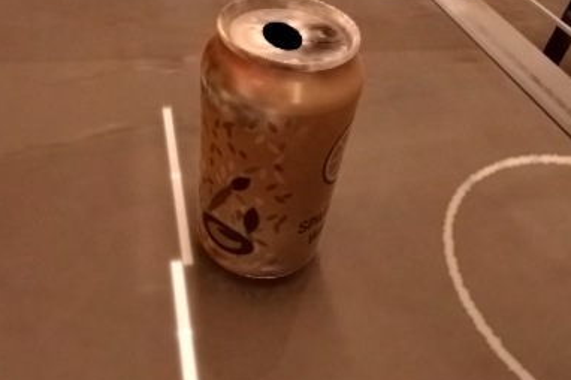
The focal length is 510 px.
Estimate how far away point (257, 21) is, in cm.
20.2
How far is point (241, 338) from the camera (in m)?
0.239
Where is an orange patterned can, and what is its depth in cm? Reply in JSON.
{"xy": [250, 178], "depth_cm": 20.8}
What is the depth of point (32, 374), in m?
0.220
